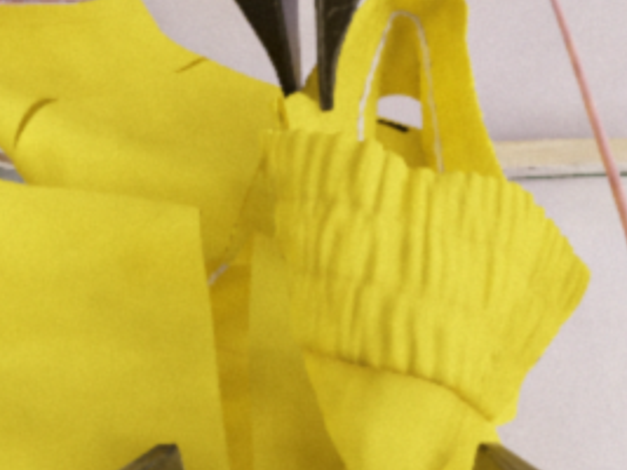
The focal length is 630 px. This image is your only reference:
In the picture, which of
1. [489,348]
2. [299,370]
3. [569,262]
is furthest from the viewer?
[299,370]

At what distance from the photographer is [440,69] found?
39.0cm

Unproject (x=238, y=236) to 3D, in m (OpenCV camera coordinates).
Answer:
(-0.037, 0.000, 0.312)

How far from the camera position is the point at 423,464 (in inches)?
4.72

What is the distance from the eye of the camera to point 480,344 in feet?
0.443

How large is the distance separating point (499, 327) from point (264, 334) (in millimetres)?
95

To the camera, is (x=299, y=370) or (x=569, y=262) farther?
(x=299, y=370)

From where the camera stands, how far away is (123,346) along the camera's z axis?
191 mm

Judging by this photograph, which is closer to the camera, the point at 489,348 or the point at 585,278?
the point at 489,348

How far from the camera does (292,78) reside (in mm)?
271

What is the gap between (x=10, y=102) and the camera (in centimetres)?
30.0

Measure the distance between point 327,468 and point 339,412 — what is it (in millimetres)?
54

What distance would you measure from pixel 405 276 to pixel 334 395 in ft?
0.098

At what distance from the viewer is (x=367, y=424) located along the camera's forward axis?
0.119 meters

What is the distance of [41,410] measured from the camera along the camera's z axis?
0.158 m

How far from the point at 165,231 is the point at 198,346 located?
5.1 centimetres

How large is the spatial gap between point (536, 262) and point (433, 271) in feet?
0.124

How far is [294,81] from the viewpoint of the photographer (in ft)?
0.892

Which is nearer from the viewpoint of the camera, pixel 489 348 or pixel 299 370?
pixel 489 348

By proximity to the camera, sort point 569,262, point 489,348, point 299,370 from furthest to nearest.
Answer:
1. point 299,370
2. point 569,262
3. point 489,348

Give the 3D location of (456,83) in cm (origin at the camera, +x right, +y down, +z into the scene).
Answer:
(8.4, -9.2, 36.3)

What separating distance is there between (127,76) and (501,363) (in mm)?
382

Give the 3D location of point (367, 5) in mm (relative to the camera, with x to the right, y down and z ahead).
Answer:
(29, -132, 343)
